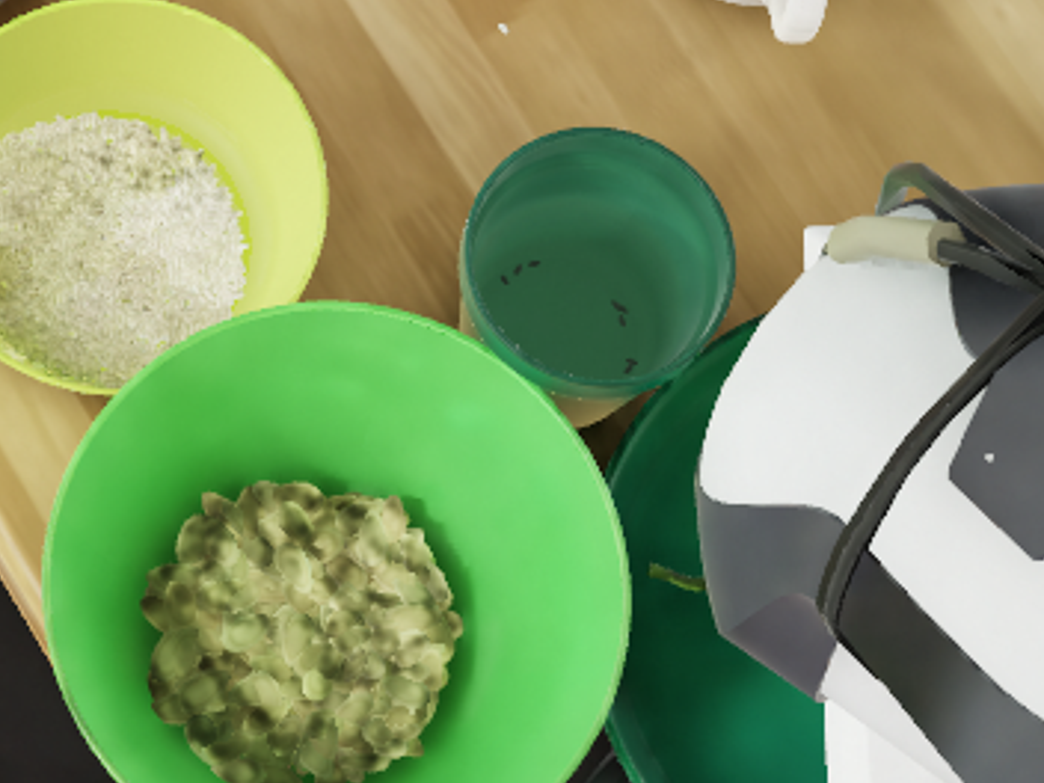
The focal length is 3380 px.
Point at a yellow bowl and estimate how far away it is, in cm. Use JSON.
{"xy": [188, 48], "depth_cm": 98.9}
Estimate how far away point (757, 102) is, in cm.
102.6
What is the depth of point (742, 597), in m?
0.574
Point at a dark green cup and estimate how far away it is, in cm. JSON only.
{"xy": [591, 229], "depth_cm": 98.3}
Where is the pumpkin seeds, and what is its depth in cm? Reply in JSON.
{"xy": [372, 737], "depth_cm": 93.8}
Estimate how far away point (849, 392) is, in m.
0.554
